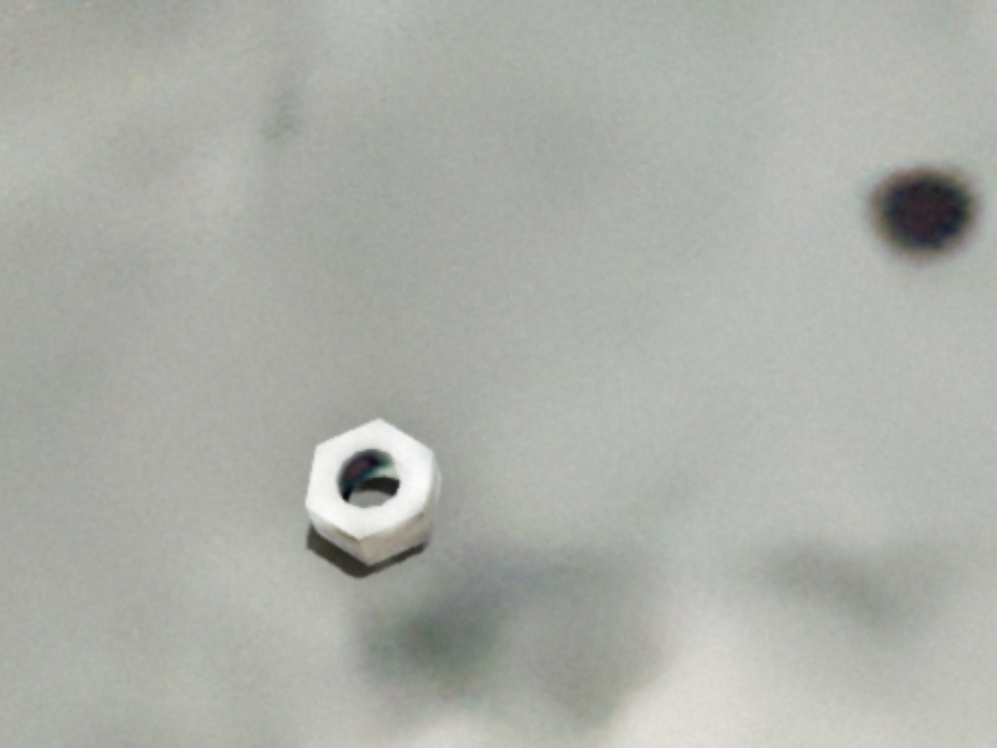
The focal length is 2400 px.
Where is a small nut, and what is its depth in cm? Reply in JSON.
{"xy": [382, 533], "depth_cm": 29.0}
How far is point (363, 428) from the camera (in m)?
0.296
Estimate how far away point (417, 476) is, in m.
0.291
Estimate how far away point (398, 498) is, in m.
0.290
